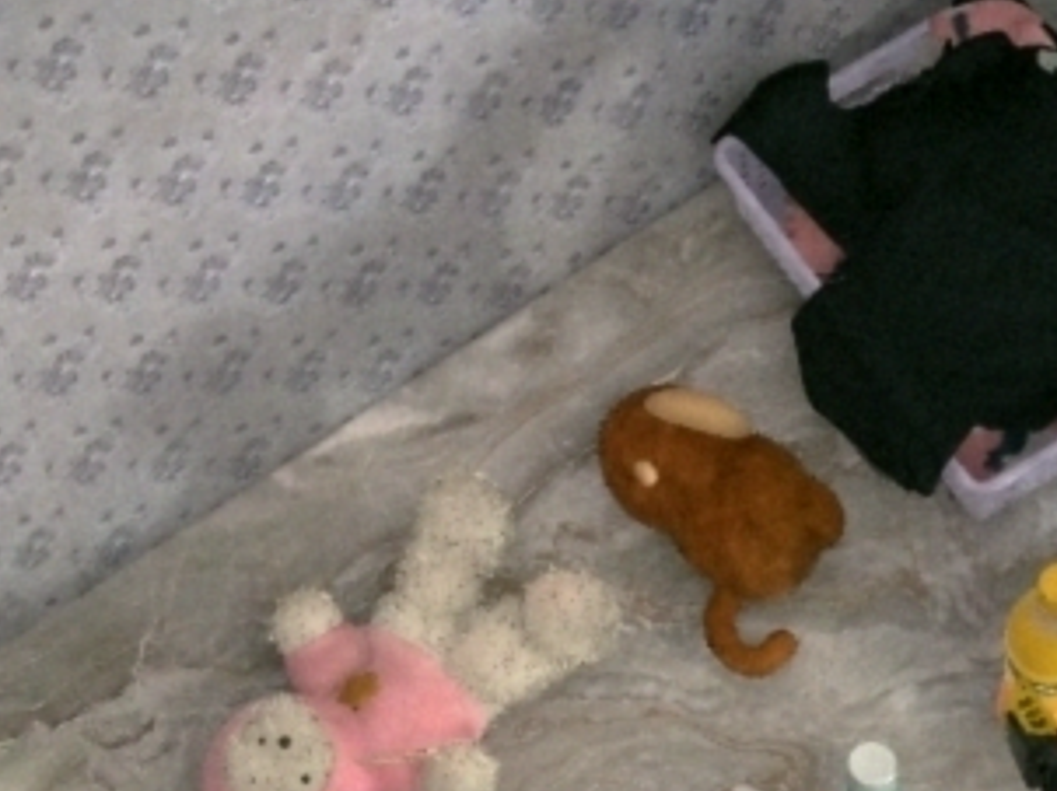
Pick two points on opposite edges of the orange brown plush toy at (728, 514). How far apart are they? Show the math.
Actual span ≈ 10.8 cm
Edges: (675, 550), (803, 465)
Span in pixels = √((803 - 675)² + (550 - 465)²) = 154 px
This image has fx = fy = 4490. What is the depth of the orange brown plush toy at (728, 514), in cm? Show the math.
Depth = focal length × actual span / span in pixels = 4490 × 10.8 / 154 = 314.9 cm
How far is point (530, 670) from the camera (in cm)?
308.1
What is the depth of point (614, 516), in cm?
322.6
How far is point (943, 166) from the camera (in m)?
3.197
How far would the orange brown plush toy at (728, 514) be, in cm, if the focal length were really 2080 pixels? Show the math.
Depth = focal length × actual span / span in pixels = 2080 × 10.8 / 154 = 145.9 cm
